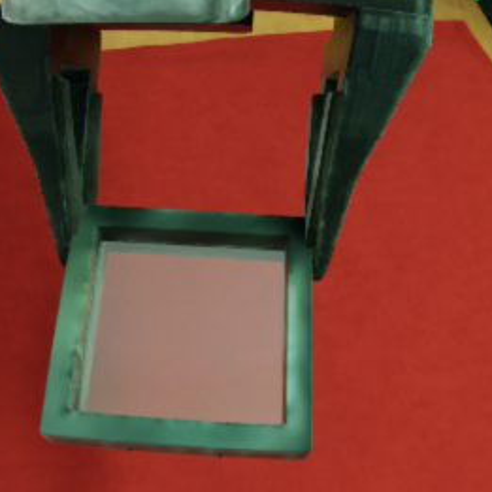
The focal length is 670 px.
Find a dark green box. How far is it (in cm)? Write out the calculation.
Pixel: (185, 285)
Endpoints: (54, 325), (312, 339)
Size in pixels = √((312 - 54)² + (339 - 325)²) = 258 px
Actual size ≈ 6.8 cm
Depth = focal length × actual size / size in pixels = 670 × 6.8 / 258 = 17.7 cm
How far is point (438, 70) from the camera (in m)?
0.417
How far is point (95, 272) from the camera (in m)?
0.192
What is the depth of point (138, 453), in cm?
29.3
